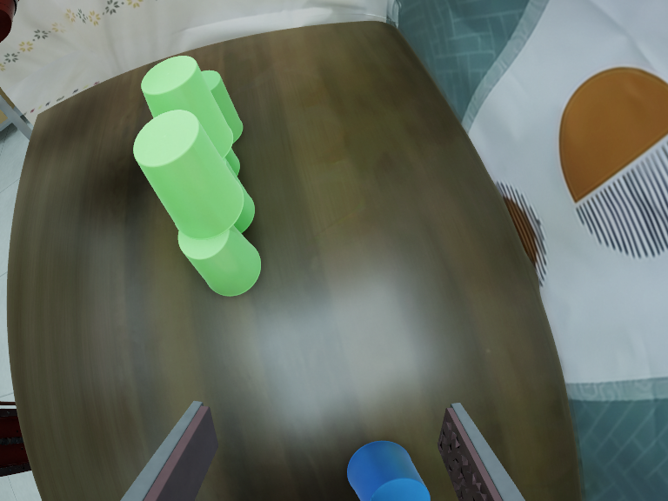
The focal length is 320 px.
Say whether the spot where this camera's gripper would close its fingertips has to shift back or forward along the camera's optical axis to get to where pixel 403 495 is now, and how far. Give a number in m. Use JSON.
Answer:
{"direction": "forward", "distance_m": 0.069}

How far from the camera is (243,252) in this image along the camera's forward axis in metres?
0.26

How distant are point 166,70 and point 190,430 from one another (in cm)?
21.8

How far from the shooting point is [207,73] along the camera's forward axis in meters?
0.29

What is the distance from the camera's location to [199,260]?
22.2 centimetres

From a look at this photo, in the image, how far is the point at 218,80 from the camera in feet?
0.94

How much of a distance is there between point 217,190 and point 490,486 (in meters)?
0.20

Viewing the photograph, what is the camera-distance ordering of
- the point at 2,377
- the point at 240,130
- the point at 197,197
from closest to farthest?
the point at 197,197, the point at 240,130, the point at 2,377

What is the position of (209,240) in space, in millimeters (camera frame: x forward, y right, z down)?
(225, -92, -7)

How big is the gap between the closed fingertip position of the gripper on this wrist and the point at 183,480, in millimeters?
50

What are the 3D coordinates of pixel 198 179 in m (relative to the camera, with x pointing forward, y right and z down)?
(0.174, -0.079, -0.042)

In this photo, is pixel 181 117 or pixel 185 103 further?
pixel 185 103

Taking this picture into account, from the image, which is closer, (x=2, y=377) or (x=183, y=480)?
(x=183, y=480)

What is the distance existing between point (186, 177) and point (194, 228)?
5.2 cm

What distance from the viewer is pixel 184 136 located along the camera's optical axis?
157mm

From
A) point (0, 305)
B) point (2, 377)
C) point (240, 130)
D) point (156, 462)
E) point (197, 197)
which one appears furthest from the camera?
point (0, 305)

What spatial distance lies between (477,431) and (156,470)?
91mm

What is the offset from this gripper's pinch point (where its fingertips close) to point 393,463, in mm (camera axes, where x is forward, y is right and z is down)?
(101, 47, 94)

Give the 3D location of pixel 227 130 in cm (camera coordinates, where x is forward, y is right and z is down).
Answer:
(24.5, -8.8, -9.9)

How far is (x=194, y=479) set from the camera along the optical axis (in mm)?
74

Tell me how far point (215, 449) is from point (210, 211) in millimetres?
149

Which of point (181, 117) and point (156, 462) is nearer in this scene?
point (156, 462)

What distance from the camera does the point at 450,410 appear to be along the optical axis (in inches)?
3.66

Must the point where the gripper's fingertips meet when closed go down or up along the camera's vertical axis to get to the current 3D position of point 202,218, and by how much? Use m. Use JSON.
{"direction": "up", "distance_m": 0.084}

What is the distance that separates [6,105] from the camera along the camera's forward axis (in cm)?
37.3

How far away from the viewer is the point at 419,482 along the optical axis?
0.17 meters
